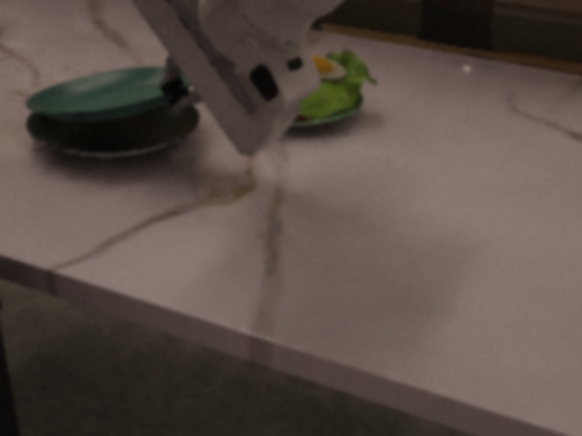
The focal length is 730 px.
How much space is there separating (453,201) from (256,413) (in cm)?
90.0

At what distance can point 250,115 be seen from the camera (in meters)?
0.687

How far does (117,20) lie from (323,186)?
658mm

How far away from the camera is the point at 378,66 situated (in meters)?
1.069

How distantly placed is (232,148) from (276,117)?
148 mm

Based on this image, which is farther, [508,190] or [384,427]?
[384,427]

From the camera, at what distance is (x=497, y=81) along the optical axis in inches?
40.65

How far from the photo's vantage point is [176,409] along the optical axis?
1493mm

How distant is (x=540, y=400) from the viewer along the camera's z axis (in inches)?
18.90

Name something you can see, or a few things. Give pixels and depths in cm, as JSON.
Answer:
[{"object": "teal plate", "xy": [126, 84], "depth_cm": 85.8}]

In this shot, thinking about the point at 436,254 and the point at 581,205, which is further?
the point at 581,205

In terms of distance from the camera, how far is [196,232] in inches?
25.59

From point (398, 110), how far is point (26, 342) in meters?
1.099

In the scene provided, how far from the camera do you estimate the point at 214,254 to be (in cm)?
62.1

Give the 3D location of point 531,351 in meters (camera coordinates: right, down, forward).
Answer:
(0.172, 0.095, 0.522)

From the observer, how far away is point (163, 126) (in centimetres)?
83.3

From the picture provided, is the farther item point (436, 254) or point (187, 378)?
point (187, 378)

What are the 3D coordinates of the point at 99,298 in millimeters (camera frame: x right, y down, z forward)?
(-147, 61, 585)
